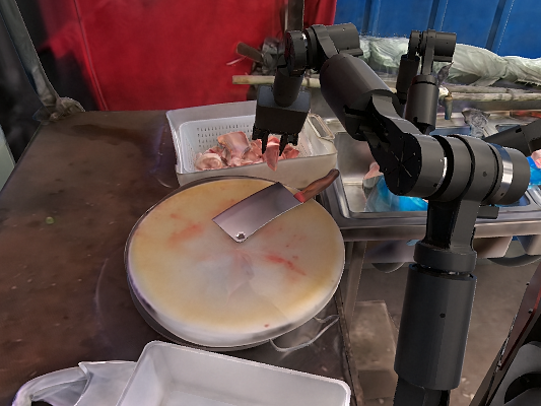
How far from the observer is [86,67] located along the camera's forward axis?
63.58 inches

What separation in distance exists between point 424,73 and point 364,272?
1209mm

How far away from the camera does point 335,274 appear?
0.88 metres

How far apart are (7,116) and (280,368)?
4.734 ft

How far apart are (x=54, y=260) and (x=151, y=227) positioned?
257 millimetres

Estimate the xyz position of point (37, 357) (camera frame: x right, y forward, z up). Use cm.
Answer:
(-41.9, 87.7, -27.8)

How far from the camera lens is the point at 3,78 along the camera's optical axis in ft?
5.28

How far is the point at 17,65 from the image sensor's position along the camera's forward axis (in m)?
1.59

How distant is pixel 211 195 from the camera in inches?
41.72

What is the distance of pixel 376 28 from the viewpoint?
162.4cm

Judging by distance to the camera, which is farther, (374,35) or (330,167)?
(374,35)

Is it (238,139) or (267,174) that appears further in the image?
(238,139)

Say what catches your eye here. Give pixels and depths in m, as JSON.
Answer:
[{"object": "round cutting board", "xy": [277, 274], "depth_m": 0.891}, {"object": "steel cleaver", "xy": [242, 217], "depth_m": 1.008}, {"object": "pink raw meat", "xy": [235, 145], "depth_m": 1.293}]

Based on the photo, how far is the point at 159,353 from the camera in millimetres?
791

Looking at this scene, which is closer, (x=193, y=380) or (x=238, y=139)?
(x=193, y=380)

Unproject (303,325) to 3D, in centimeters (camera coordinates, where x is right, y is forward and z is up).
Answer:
(6.5, 93.4, -23.7)

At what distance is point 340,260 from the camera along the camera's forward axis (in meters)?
0.91

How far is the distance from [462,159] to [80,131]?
4.115ft
